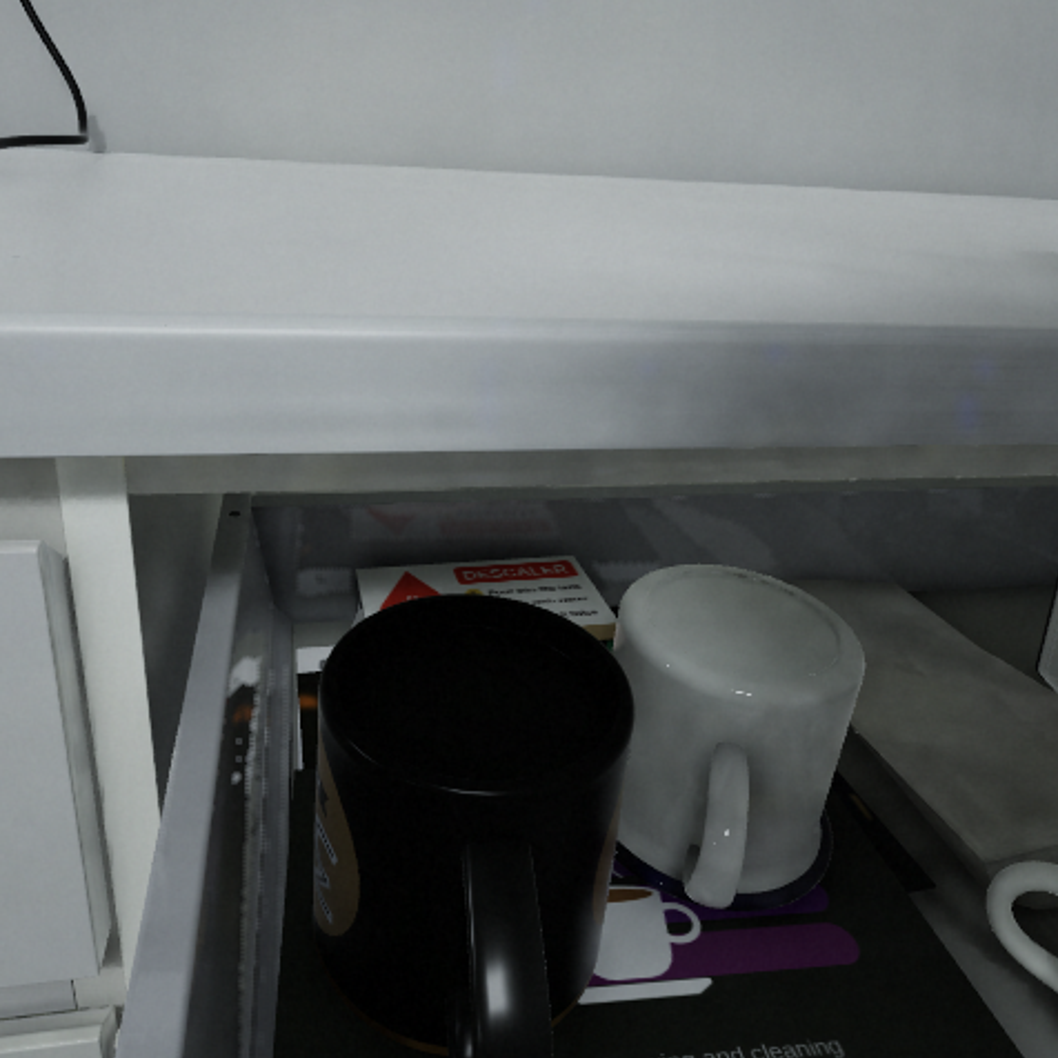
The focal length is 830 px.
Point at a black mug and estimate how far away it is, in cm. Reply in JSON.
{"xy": [447, 801], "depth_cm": 19.2}
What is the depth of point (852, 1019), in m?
0.240
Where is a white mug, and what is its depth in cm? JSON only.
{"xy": [725, 710], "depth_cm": 25.0}
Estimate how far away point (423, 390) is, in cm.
21.3
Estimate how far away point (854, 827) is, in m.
0.306
